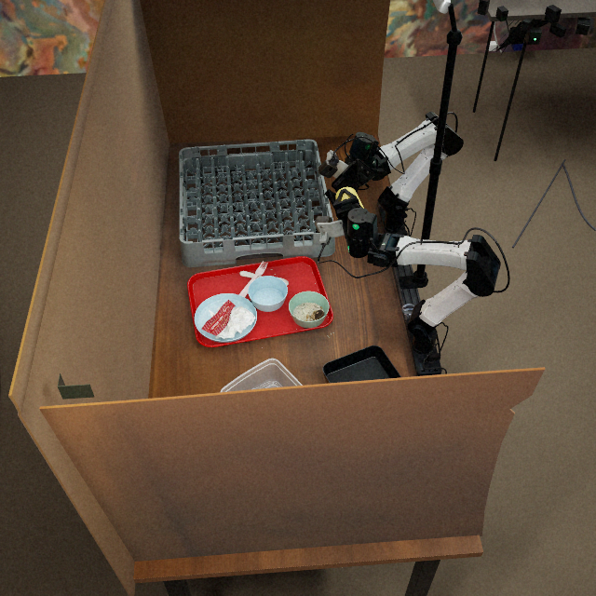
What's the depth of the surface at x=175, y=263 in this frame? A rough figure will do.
2.3 m.

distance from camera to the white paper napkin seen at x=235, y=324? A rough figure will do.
2.1 m.

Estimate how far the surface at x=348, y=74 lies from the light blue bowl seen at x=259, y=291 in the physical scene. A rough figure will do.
0.9 m.

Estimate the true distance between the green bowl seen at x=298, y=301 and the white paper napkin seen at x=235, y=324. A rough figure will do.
0.2 m.

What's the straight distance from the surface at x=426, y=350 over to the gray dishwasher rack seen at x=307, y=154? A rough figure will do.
1.0 m.

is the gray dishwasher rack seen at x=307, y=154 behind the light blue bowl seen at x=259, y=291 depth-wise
Yes.

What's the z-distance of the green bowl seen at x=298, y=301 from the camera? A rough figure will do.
2.2 m.

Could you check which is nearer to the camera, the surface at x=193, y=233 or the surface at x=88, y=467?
The surface at x=88, y=467.

